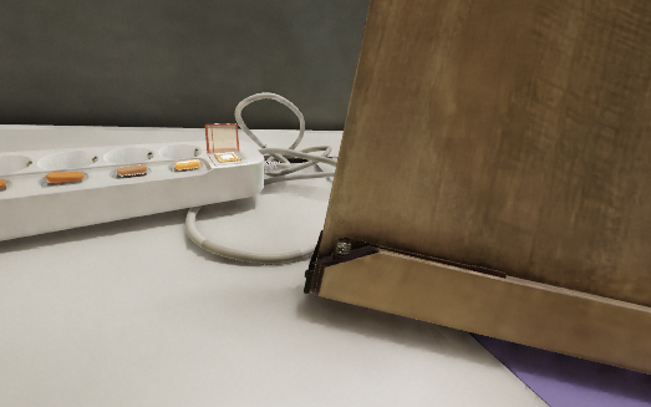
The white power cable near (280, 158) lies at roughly 37 cm from the camera.
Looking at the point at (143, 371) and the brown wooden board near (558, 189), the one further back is the brown wooden board near (558, 189).
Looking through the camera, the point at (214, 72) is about 47 cm away.
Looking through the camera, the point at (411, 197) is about 20 cm away.
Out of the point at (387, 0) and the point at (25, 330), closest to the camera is the point at (25, 330).
